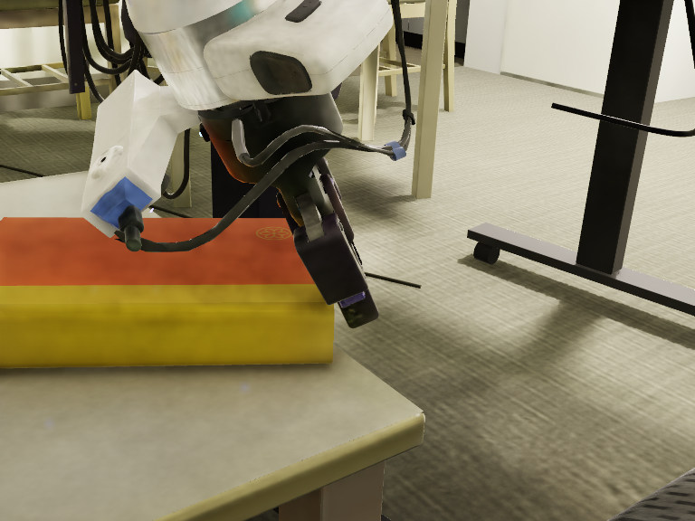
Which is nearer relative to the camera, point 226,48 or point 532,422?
point 226,48

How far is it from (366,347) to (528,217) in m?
0.855

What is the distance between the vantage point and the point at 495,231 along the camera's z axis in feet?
5.916

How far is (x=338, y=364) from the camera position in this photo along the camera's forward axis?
507 millimetres

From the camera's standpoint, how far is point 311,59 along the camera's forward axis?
364 mm

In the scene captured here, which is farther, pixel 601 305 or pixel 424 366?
pixel 601 305

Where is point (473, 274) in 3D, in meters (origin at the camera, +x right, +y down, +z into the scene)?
(0.279, 0.031, 1.744)

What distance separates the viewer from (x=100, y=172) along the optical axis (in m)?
0.398

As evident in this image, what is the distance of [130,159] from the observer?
390 millimetres

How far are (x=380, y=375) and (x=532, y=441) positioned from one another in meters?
0.281

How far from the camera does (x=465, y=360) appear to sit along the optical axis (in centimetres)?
139.8

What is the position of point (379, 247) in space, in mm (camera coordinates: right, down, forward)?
(76, -31, 1867)

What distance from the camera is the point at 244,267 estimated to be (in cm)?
53.7

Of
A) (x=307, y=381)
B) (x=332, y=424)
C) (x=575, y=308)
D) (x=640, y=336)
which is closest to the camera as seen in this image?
(x=332, y=424)

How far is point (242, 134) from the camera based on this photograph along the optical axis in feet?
1.288

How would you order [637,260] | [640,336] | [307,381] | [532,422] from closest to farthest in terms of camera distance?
[307,381], [532,422], [640,336], [637,260]

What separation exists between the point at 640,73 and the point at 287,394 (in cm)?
121.0

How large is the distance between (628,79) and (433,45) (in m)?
0.683

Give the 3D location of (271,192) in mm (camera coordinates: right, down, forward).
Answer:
(-80, -73, 839)

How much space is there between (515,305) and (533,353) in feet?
0.638

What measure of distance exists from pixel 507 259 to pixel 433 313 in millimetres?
354

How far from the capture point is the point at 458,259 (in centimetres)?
182.1
